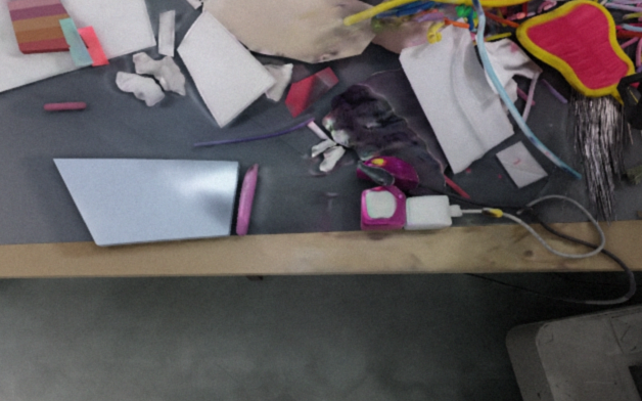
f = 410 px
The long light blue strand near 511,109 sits fifty-two centimetres from the camera.
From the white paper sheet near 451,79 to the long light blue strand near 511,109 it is nine centimetres.
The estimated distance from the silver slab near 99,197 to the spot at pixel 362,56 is forty-five centimetres.
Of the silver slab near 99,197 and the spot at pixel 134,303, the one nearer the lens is the silver slab near 99,197.
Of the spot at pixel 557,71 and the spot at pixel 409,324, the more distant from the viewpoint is the spot at pixel 409,324.
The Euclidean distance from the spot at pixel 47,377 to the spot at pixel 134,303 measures thirty-two centimetres.
